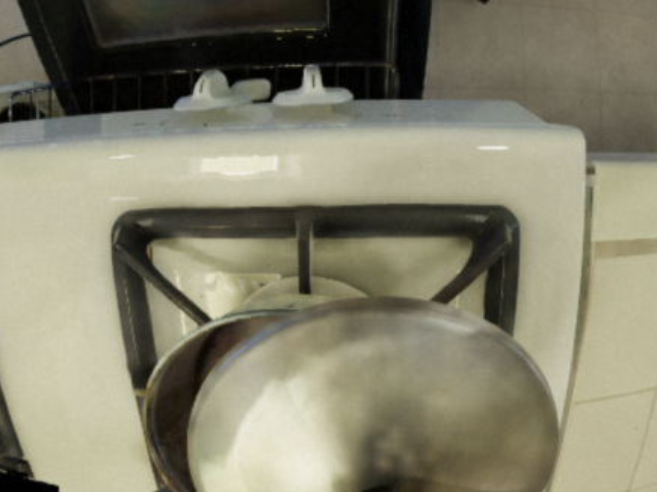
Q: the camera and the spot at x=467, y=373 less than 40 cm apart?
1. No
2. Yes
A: 2
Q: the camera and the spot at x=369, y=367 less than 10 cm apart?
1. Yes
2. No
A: 2
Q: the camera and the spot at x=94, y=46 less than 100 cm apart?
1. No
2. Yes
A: 2
